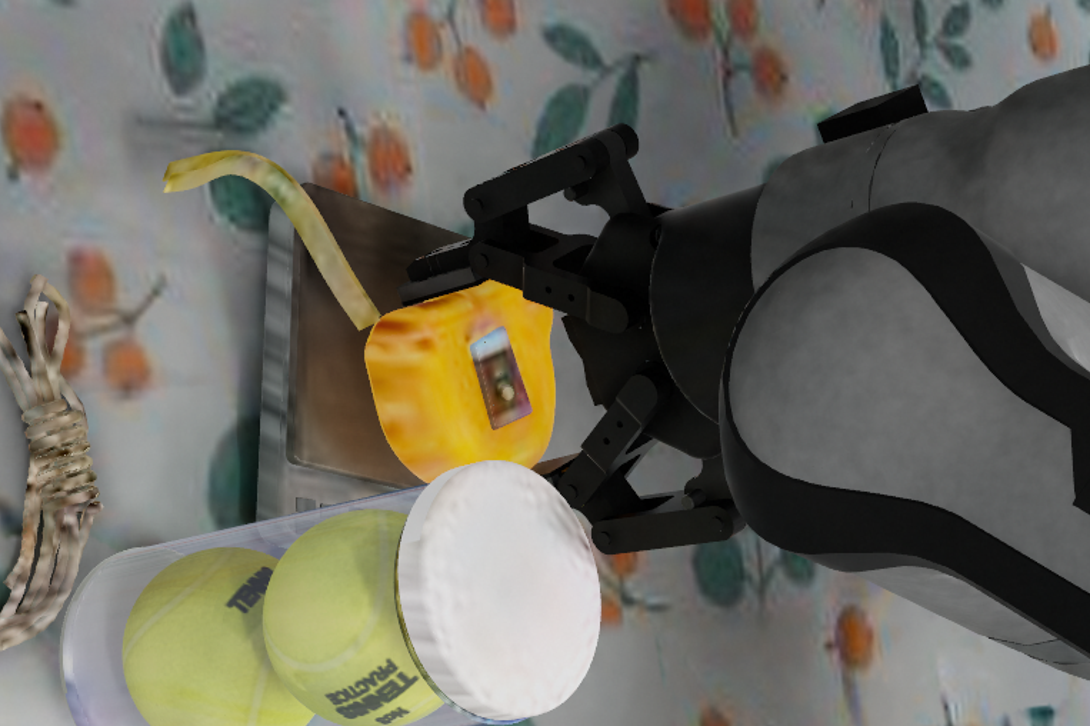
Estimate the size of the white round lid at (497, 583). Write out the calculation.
True span ≈ 7.6 cm
Opposite edges: (468, 464), (530, 715)
Span in pixels = √((530 − 468)² + (715 − 464)²) = 259 px
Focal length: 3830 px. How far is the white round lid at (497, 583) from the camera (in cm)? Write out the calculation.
Distance from the camera = focal length × true span / span in pixels = 3830 × 7.6 / 259 = 112.4 cm
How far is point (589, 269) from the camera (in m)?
1.234
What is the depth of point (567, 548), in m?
1.144
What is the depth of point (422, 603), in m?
1.098
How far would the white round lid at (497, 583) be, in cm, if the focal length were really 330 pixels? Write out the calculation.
Distance from the camera = focal length × true span / span in pixels = 330 × 7.6 / 259 = 9.7 cm
